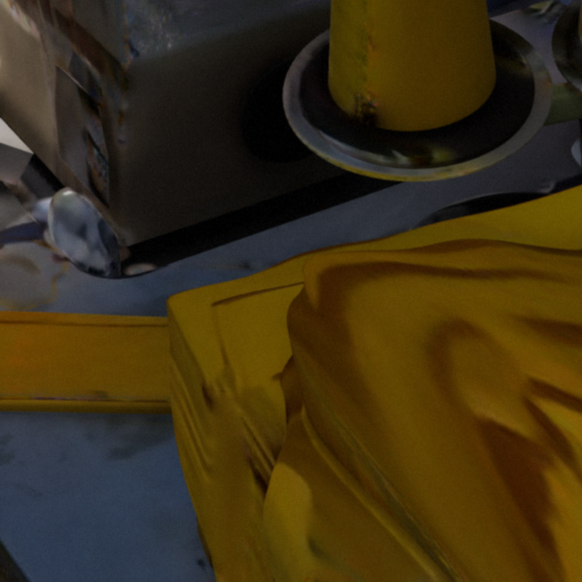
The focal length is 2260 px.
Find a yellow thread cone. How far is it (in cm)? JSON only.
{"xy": [430, 36], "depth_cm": 94.0}
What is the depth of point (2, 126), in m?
1.228
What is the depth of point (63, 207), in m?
1.176
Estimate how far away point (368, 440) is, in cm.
79.7
